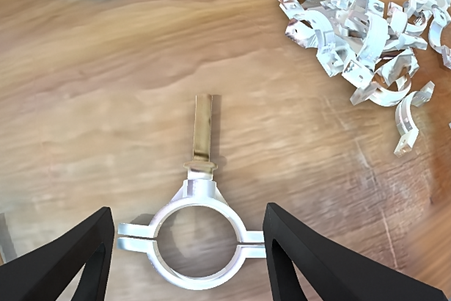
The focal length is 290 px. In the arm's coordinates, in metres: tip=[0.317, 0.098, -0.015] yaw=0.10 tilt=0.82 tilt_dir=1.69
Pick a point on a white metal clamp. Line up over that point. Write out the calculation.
White metal clamp: pixel (198, 192)
Spot straight below the gripper: (192, 224)
Gap right in the image ~ 0.004 m
Gap up in the image ~ 0.019 m
Image right, in the arm's axes = (cos(yaw), sin(yaw)) = (cos(0.10), sin(0.10)) = (0.995, 0.100)
Image up, in the arm's axes = (-sin(yaw), cos(yaw)) = (-0.100, 0.995)
Move = gap right * image right + gap up * image up = 0.004 * (0.995, 0.100) + 0.019 * (-0.100, 0.995) = (0.002, 0.019) m
New position = tip + move = (0.317, 0.098) + (0.002, 0.019) = (0.319, 0.117) m
Distance to move = sqrt(0.002**2 + 0.019**2) = 0.019 m
Lined up before the move (within 0.02 m)? 0.019 < 0.02, so yes
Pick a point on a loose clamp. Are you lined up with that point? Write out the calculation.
Loose clamp: pixel (359, 23)
Spot straight below the gripper: (192, 224)
Gap right in the image ~ 0.135 m
Gap up in the image ~ 0.142 m
Image right, in the arm's axes = (cos(yaw), sin(yaw)) = (cos(0.10), sin(0.10)) = (0.995, 0.100)
Image up, in the arm's axes = (-sin(yaw), cos(yaw)) = (-0.100, 0.995)
Move = gap right * image right + gap up * image up = 0.135 * (0.995, 0.100) + 0.142 * (-0.100, 0.995) = (0.120, 0.155) m
New position = tip + move = (0.317, 0.098) + (0.120, 0.155) = (0.437, 0.253) m
Distance to move = sqrt(0.120**2 + 0.155**2) = 0.196 m
Lined up (within 0.02 m)? 0.196 >= 0.02, so no
